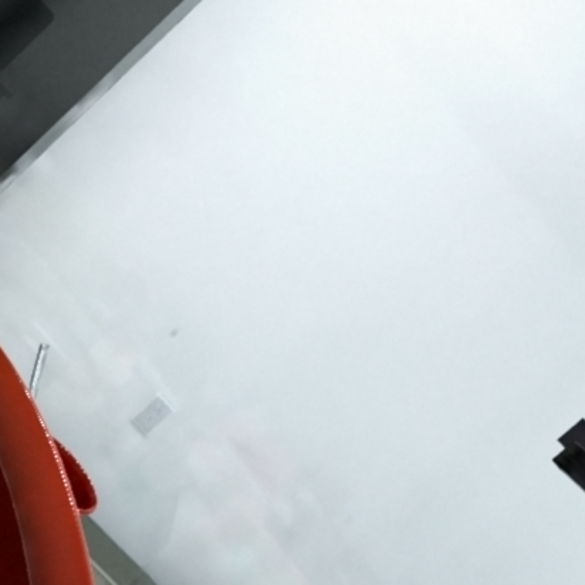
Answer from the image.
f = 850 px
[request] Estimate how far from the lens the surface at [17, 432] is.
[reply] 7.7cm
[request] What's the range from the camera to the surface at [40, 507]?
[reply] 7.1cm
[request] the depth at the surface at [68, 511]?
[reply] 7.1cm
[request] Please compute the straight-line distance between the surface at [40, 507] and the surface at [0, 490].
[reply] 3.5cm
